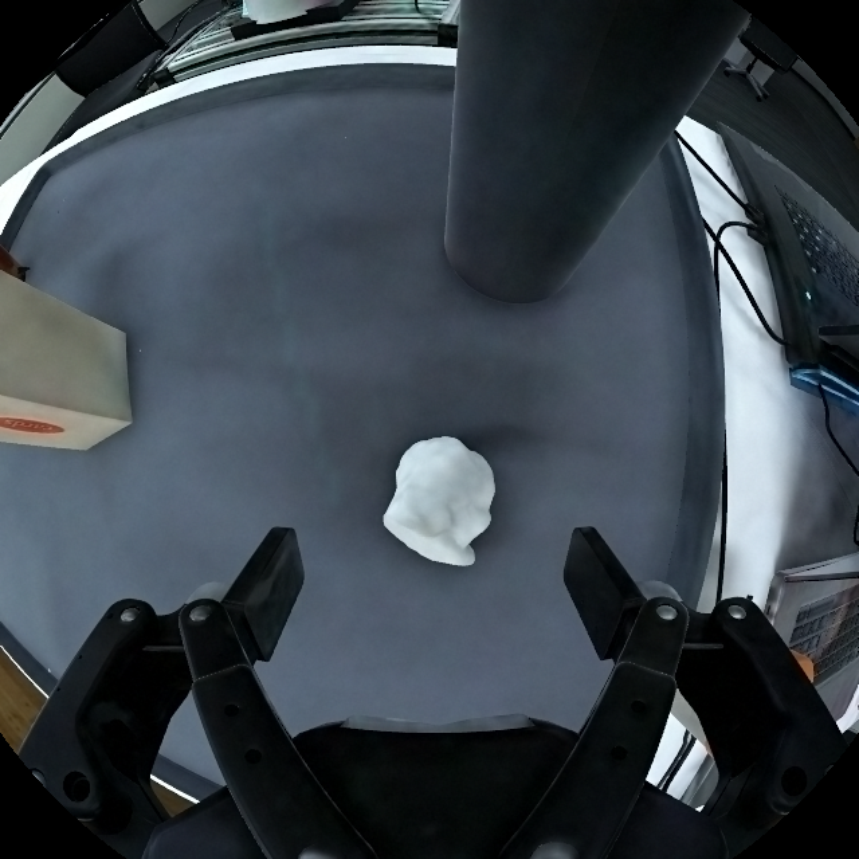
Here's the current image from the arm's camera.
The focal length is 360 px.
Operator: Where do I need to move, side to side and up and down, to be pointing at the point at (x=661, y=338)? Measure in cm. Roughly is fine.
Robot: Roughly 14 centimeters to the right and 7 centimeters up.
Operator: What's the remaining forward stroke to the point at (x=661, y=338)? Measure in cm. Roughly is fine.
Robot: 9 centimeters forward.
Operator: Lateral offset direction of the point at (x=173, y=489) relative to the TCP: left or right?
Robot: Left.
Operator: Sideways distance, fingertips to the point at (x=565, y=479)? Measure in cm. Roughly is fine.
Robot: I'd say 7 centimeters to the right.
